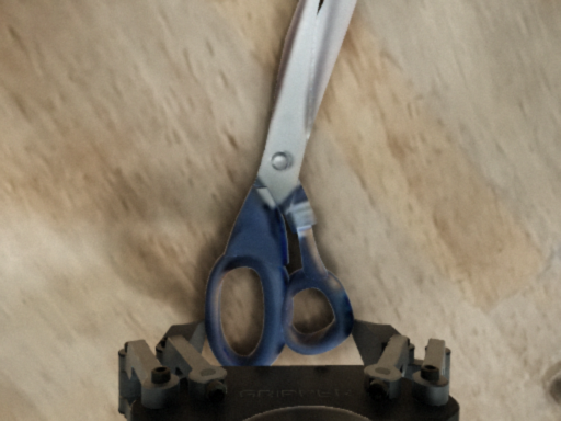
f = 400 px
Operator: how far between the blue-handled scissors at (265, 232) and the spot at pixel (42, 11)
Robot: 14.0 cm.
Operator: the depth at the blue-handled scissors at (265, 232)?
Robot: 19.4 cm.
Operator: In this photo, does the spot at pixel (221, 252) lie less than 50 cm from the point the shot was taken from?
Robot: Yes.
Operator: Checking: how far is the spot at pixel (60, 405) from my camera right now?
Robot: 23.6 cm.
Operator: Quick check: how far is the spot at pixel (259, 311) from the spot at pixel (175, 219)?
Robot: 6.9 cm.
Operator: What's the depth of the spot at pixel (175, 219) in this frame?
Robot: 20.5 cm.
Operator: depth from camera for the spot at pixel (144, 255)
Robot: 21.0 cm.
